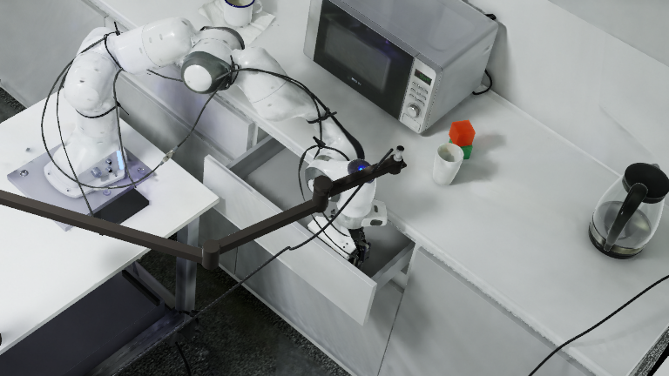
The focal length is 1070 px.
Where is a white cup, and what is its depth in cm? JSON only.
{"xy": [243, 9], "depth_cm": 310.4}
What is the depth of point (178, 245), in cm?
206.0
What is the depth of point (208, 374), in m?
3.406
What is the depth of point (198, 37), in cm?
254.3
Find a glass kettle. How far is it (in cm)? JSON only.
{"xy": [628, 227], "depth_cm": 266.2}
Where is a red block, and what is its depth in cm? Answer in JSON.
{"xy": [462, 129], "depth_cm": 285.5}
